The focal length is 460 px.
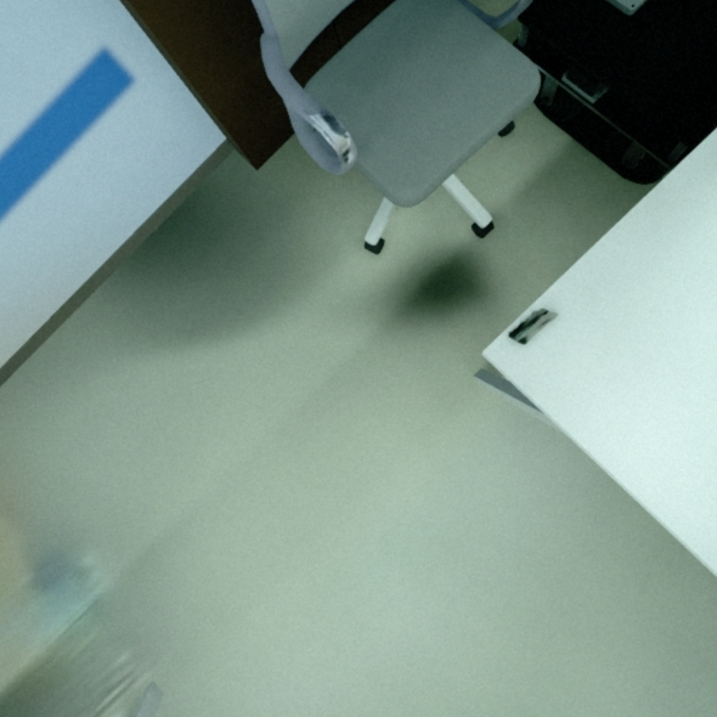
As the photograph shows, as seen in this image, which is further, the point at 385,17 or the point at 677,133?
the point at 385,17

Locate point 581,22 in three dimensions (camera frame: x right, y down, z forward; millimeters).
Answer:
(526, -791, 1090)

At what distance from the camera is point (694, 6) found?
1.046 metres

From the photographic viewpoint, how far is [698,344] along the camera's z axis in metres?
0.633

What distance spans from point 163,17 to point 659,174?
4.313ft

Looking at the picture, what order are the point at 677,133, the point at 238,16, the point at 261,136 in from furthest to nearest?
the point at 261,136, the point at 238,16, the point at 677,133

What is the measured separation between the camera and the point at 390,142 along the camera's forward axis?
3.630ft

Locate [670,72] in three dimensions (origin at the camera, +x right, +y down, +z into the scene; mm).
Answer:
(700, -642, 1036)

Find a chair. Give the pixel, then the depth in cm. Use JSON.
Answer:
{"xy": [427, 57], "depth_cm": 112.2}

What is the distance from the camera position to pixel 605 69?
1064 mm

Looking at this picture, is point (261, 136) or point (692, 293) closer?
point (692, 293)

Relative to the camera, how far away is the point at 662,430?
0.626m

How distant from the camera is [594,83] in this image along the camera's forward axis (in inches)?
43.28

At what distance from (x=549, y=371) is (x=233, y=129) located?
125.3 centimetres

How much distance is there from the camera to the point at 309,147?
1.210m

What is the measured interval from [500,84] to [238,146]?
838 mm

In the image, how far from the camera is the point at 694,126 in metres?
1.011

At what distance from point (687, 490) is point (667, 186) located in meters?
0.430
